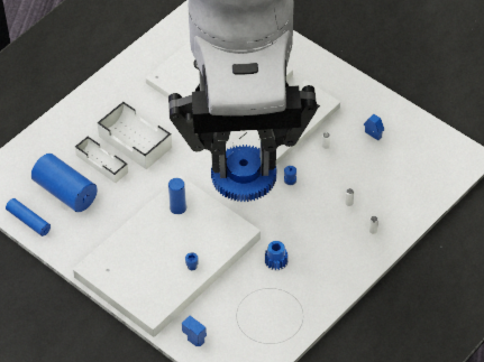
1. Does the thick blue cylinder at <70, 181> measure wider than 0.2 ft across? True or false?
false
2. Measure longest side of the thick blue cylinder at <70, 181>. Answer in feet. Digits only.
0.2
3. Depth estimate for the thick blue cylinder at <70, 181>, please. Answer in feet. Digits only.
5.1
